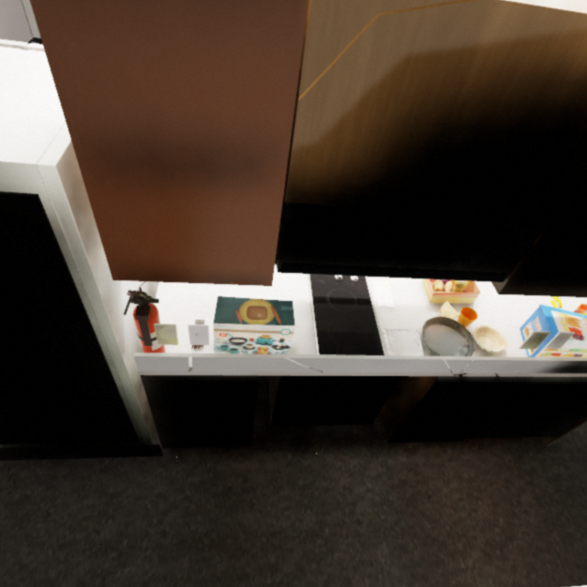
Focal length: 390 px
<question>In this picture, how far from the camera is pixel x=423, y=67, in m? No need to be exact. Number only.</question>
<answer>0.8</answer>
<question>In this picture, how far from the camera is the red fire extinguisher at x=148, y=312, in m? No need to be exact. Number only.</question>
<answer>1.3</answer>
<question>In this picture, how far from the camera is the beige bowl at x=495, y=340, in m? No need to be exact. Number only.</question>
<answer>1.8</answer>
